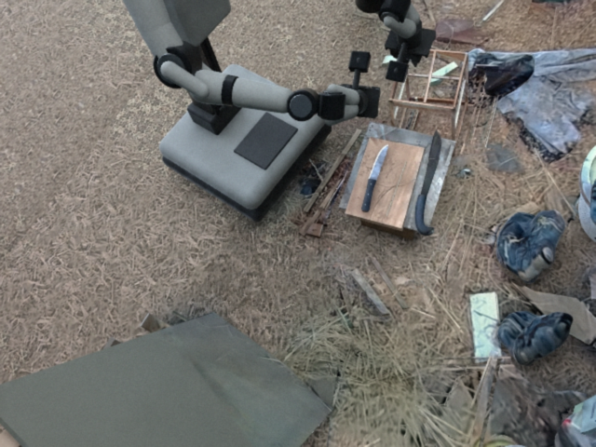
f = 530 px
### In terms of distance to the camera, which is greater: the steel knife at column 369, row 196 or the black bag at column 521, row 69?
The black bag.

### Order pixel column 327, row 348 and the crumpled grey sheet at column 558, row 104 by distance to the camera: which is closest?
Pixel column 327, row 348.

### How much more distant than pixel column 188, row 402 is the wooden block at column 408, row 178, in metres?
0.54 m.

